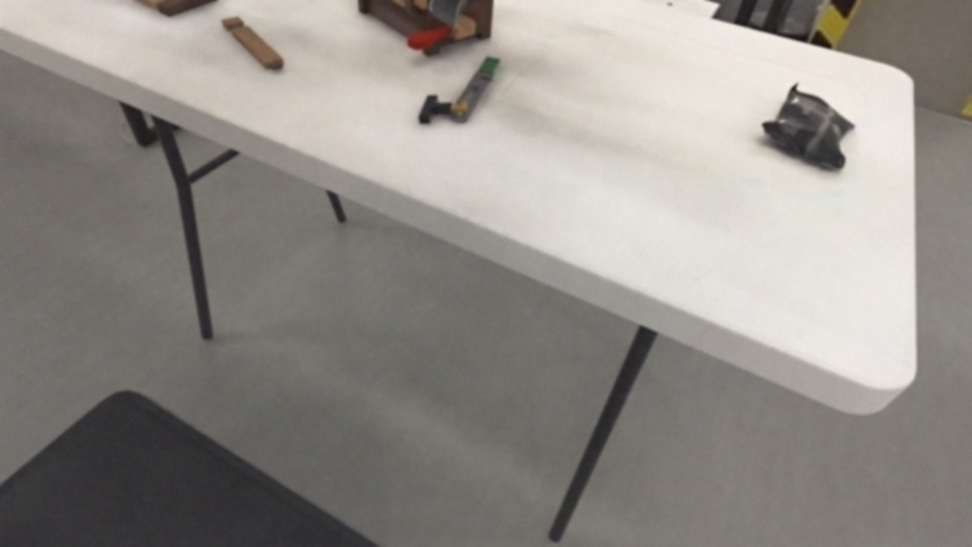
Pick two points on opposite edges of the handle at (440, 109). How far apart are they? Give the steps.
Real span ≈ 4.9 cm
Edge pixels: (420, 109), (467, 109)
Apparent span = 467 - 420 = 47 px
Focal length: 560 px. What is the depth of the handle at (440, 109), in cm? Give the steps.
Distance = focal length × real span / apparent span = 560 × 4.9 / 47 = 58.4 cm
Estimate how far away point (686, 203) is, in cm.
53.6
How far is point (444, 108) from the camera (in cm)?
59.7
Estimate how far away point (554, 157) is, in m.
0.57
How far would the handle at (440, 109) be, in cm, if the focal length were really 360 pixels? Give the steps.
Distance = focal length × real span / apparent span = 360 × 4.9 / 47 = 37.5 cm
